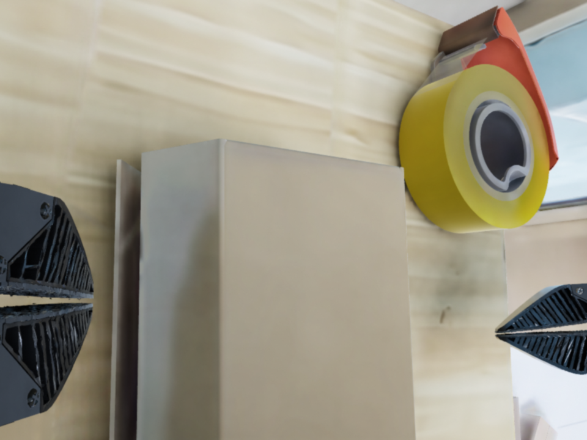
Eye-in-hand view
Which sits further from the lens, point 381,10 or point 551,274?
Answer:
point 551,274
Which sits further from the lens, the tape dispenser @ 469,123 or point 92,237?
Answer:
the tape dispenser @ 469,123
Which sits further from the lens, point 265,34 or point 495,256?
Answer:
point 495,256
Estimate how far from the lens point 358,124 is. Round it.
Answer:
approx. 43cm
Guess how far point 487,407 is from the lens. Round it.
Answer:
approx. 48cm
